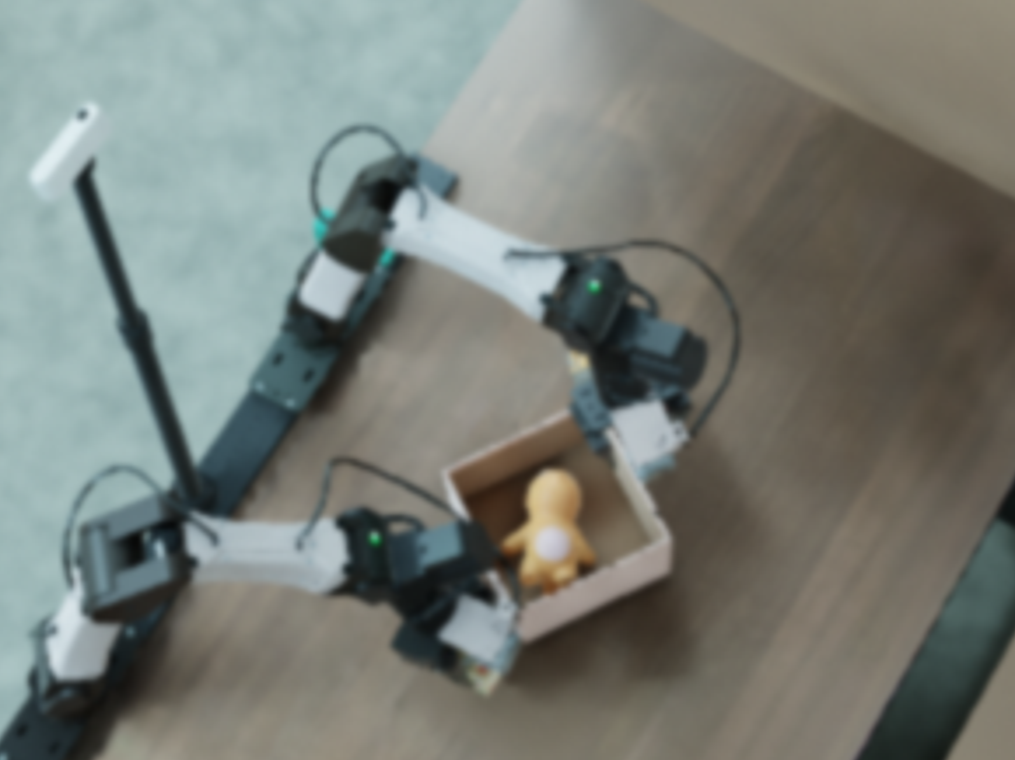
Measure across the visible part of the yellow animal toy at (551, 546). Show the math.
True size: about 11.8 cm
Endpoints: (533, 584), (578, 490)
Size in the image = sqrt((578 - 533)^2 + (584 - 490)^2) = 104 px
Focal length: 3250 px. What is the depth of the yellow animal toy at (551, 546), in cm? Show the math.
Distance = focal length * true size / size in the image = 3250 * 11.8 / 104 = 368.8 cm
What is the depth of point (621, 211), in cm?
372.5
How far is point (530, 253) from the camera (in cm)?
319.9
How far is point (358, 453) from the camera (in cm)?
360.7
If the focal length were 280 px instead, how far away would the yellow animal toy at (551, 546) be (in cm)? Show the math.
Distance = focal length * true size / size in the image = 280 * 11.8 / 104 = 31.8 cm
